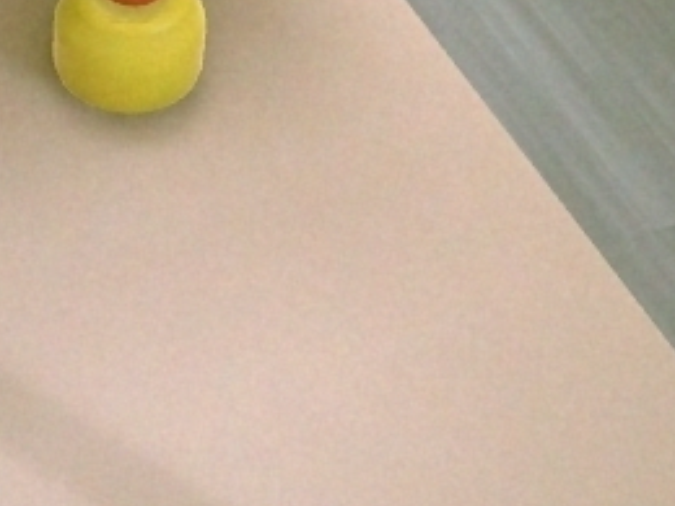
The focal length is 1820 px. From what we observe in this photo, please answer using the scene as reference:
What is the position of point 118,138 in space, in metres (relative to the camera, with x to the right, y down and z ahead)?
(-0.088, -0.046, 0.725)

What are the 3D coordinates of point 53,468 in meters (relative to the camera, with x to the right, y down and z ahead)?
(-0.098, 0.075, 0.627)

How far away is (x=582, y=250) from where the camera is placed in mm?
720

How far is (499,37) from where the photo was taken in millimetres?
1931

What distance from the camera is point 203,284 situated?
0.685 meters

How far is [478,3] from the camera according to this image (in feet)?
6.427

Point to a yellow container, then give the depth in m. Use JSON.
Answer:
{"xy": [131, 24], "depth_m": 0.704}

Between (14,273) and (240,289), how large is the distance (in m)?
0.085

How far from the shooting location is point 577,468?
65.7 centimetres

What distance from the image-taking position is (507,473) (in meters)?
0.651

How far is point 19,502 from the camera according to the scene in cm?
61.7

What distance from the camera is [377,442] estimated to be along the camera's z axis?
652 mm

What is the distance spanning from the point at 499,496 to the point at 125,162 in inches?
7.79
